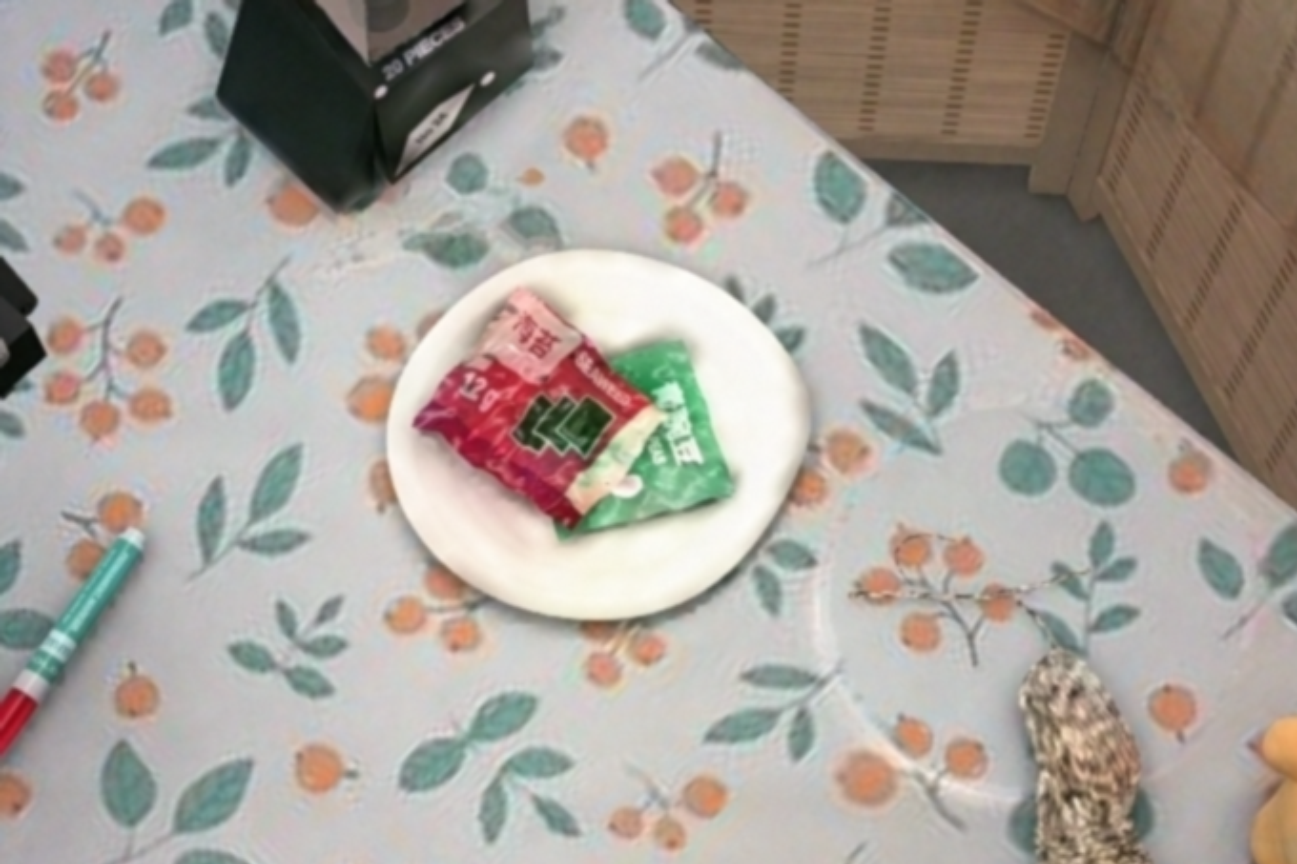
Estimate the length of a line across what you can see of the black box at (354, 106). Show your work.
True size: about 14.0 cm
Edge pixels: (225, 106), (483, 106)
Size in pixels = 483 - 225 = 258 px
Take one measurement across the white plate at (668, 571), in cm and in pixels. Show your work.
True size: about 20.6 cm
Edge pixels: (432, 328), (755, 543)
Size in pixels = sqrt((755 - 432)^2 + (543 - 328)^2) = 388 px
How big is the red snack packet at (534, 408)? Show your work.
True size: about 10.7 cm
Edge pixels: (465, 353), (622, 478)
Size in pixels = sqrt((622 - 465)^2 + (478 - 353)^2) = 201 px
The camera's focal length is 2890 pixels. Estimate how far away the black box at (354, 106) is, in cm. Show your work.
Depth = focal length * true size / size in pixels = 2890 * 14.0 / 258 = 156.8 cm
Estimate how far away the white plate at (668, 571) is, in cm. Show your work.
Depth = focal length * true size / size in pixels = 2890 * 20.6 / 388 = 153.4 cm
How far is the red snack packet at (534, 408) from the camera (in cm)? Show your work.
Depth = focal length * true size / size in pixels = 2890 * 10.7 / 201 = 153.8 cm
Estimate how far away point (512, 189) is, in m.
1.560
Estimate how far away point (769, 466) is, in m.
1.491
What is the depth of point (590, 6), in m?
1.603
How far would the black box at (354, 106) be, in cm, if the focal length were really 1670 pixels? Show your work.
Depth = focal length * true size / size in pixels = 1670 * 14.0 / 258 = 90.6 cm
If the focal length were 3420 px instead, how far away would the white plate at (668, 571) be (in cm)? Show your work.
Depth = focal length * true size / size in pixels = 3420 * 20.6 / 388 = 181.6 cm
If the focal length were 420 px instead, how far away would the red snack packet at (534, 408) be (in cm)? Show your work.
Depth = focal length * true size / size in pixels = 420 * 10.7 / 201 = 22.4 cm
